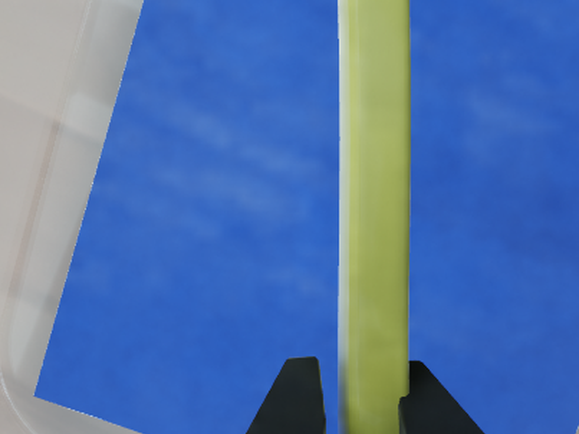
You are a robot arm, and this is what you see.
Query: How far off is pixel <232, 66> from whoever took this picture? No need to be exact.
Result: Seen from the camera, pixel <232, 66> lies at a depth of 22cm.
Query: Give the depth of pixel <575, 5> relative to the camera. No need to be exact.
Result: Measured from the camera, pixel <575, 5> is 21cm away.
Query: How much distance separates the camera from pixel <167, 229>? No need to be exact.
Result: In camera coordinates, pixel <167, 229> has a depth of 23cm.
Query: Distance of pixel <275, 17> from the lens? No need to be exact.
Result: The estimated depth of pixel <275, 17> from the camera is 21cm.
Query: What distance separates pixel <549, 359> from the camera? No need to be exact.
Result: Relative to the camera, pixel <549, 359> sits at a depth of 22cm.
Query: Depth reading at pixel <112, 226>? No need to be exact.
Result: From the lens, pixel <112, 226> is about 23cm away.
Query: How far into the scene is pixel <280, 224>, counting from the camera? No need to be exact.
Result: Measured from the camera, pixel <280, 224> is 22cm away.
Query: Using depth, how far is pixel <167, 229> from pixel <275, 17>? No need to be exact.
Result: The distance separating pixel <167, 229> and pixel <275, 17> is roughly 5cm.
